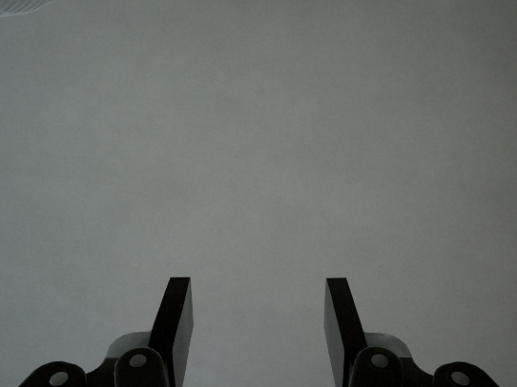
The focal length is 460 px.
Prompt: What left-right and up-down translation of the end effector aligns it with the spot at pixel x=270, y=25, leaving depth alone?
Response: Needs 0.008 m to the right and 0.086 m up to point at the spot at pixel x=270, y=25.

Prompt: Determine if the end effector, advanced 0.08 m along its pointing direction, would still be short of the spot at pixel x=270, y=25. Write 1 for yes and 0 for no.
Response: 1

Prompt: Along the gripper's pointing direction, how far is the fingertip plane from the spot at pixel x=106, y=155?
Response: Something like 0.171 m.

